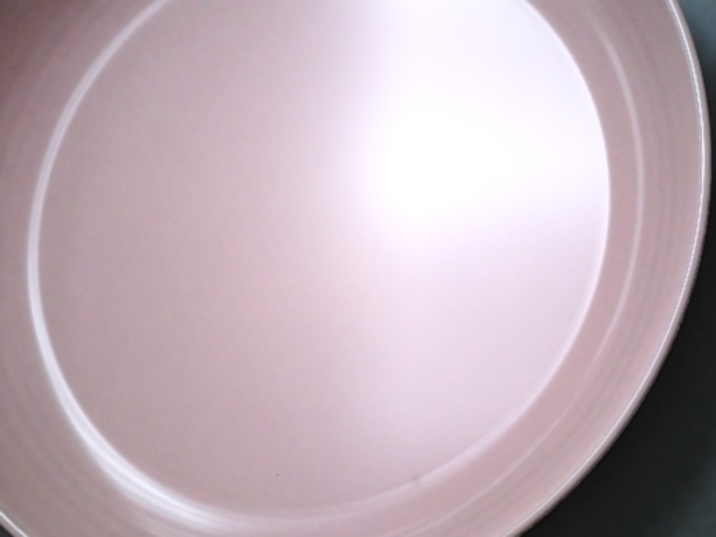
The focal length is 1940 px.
Q1. Camera-to-surface at (x=418, y=123) range?
A: 0.753 m
B: 0.461 m
A1. B

Q2. What's the camera's distance to the surface at (x=183, y=487)?
A: 0.457 m
B: 0.948 m
A2. A

Q3. What distance separates the surface at (x=241, y=125) from the camera?
A: 0.747 m
B: 0.477 m
A3. B

Q4. Can you tell how far the surface at (x=715, y=116) is from the camera?
A: 0.175 m
B: 0.279 m
C: 0.110 m
D: 0.443 m
A4. D

Q5. How much distance separates the camera from the surface at (x=244, y=353)?
A: 0.461 m
B: 0.210 m
A5. A

Q6. what depth is the surface at (x=499, y=44) at
A: 0.460 m
B: 0.263 m
C: 0.805 m
A6. A

Q7. Find the depth of the surface at (x=313, y=153).
A: 0.950 m
B: 0.468 m
A7. B

